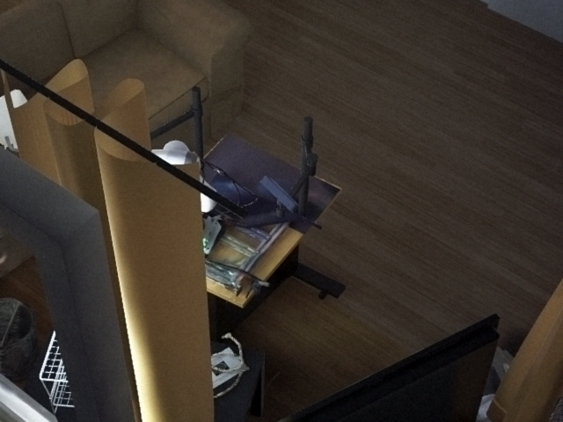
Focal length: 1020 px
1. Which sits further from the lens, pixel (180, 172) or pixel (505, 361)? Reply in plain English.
That would be pixel (505, 361).
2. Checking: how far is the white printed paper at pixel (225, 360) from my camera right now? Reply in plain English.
Approximately 4.18 m.
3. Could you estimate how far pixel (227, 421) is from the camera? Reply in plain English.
About 4.00 m.
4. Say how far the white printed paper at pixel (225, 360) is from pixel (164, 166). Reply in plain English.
They're about 2.17 m apart.
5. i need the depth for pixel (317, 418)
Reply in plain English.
That's 3.17 m.
